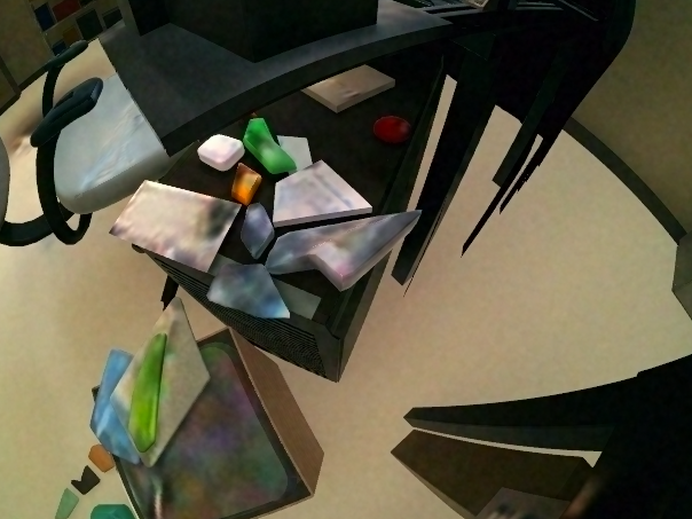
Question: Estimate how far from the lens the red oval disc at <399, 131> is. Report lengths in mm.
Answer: 326 millimetres

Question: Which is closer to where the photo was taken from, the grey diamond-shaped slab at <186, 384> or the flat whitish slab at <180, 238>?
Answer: the flat whitish slab

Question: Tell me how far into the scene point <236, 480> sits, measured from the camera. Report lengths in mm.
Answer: 330 millimetres

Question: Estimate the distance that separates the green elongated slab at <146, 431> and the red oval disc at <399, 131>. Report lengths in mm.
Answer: 515 millimetres

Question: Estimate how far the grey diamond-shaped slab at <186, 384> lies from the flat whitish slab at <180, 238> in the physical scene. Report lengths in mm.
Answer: 241 millimetres

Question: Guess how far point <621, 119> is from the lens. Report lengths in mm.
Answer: 1024 millimetres

